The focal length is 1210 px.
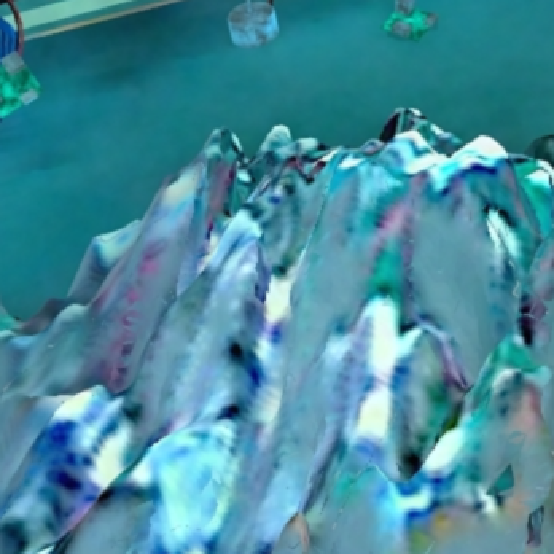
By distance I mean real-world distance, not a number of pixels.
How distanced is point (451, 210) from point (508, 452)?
8.4cm

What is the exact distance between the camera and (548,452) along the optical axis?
0.336 metres

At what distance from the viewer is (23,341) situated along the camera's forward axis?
44.5 centimetres

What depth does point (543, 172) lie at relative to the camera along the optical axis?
41.5 centimetres

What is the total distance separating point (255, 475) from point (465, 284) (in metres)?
0.089

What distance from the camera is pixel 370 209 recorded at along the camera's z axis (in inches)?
15.36

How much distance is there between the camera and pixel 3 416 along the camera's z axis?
421mm

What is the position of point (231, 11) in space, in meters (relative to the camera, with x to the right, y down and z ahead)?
(-0.023, -0.132, 0.598)

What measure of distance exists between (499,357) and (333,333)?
51mm

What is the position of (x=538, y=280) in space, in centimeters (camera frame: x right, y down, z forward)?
(7.9, 0.1, 36.5)

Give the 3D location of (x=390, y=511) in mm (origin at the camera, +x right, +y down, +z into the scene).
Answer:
(31, 64, 336)

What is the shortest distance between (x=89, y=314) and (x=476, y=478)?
0.534 feet

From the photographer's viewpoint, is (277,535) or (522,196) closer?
(277,535)

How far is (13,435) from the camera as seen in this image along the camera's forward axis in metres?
0.412

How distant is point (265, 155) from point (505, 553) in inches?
8.19

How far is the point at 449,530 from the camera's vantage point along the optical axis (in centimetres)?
33.4

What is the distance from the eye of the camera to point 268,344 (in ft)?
1.291

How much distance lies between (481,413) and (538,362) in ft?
0.087

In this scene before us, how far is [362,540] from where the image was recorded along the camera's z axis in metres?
0.337

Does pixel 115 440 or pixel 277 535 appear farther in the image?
pixel 115 440
